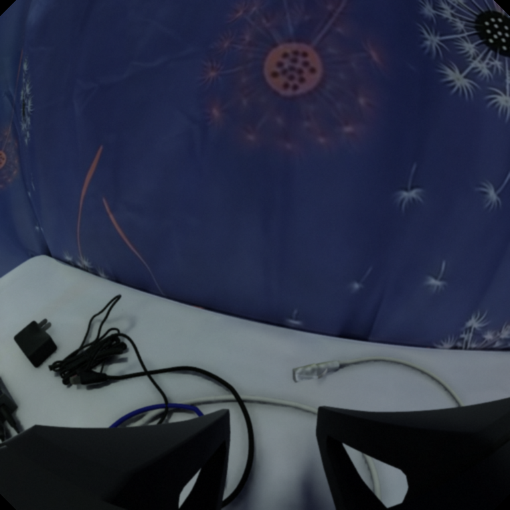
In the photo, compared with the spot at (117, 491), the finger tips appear higher.
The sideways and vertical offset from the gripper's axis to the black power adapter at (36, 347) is 24 cm to the left and 2 cm down.
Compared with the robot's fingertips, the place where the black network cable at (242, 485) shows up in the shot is lower.
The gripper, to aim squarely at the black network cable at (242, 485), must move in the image down.
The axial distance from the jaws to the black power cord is 8 cm.
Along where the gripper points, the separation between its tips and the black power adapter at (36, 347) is 9 cm.
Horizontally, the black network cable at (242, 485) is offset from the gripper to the left.
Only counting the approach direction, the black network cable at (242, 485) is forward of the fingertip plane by 3 cm.
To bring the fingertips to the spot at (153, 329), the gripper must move 12 cm to the left, 1 cm up and 16 cm forward.
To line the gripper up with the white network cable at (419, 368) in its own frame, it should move 16 cm to the right and 3 cm down.
